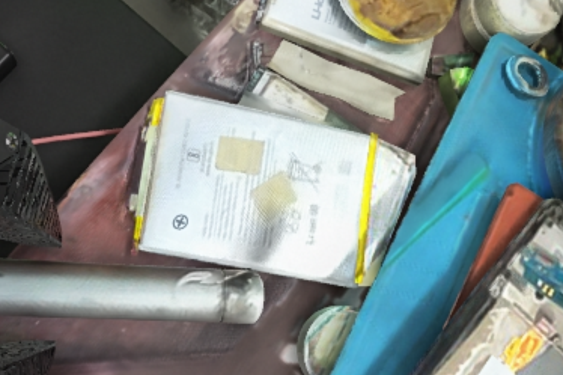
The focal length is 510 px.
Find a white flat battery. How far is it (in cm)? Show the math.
Position in the image: (262, 173)
Endpoints: (134, 168), (395, 225)
Apparent size = sqrt((395 - 134)**2 + (225 - 168)**2) = 267 px
Physical size ~ 11.3 cm
Depth = focal length * physical size / apparent size = 510 * 11.3 / 267 = 21.6 cm
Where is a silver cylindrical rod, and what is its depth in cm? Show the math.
Position in the image: (9, 294)
Endpoints: (19, 315), (21, 259)
Apparent size = sqrt((21 - 19)**2 + (315 - 259)**2) = 56 px
Physical size ~ 2.1 cm
Depth = focal length * physical size / apparent size = 510 * 2.1 / 56 = 19.1 cm
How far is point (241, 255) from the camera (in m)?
0.210
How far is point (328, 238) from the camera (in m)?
0.218
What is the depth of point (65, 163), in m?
0.693
